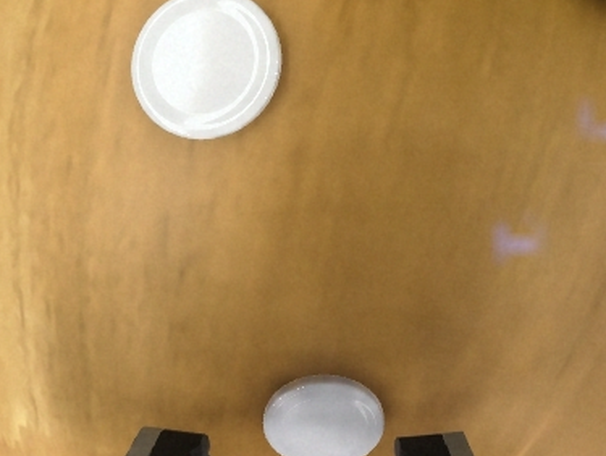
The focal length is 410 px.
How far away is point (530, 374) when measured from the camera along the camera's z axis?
8.9 centimetres

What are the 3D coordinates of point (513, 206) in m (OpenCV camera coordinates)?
(0.044, -0.005, 0.078)

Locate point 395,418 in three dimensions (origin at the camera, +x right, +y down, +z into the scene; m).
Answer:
(0.023, 0.048, 0.093)

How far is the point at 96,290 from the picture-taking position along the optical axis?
3.45 inches

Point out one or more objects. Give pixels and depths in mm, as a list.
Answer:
- white disc [325,429]: 90 mm

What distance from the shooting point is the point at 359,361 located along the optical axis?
0.089m

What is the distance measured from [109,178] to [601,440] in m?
0.162

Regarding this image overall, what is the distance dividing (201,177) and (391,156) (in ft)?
0.124

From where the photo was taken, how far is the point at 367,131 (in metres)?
0.076

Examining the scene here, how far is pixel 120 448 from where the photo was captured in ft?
0.334

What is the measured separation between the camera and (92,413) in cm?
9.8

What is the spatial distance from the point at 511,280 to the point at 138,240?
8.3 centimetres

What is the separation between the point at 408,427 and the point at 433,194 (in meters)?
0.060

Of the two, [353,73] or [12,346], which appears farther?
[12,346]

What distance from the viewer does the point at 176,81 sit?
0.233ft

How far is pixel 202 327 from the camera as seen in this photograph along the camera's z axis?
89 millimetres

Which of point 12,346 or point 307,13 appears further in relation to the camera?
point 12,346
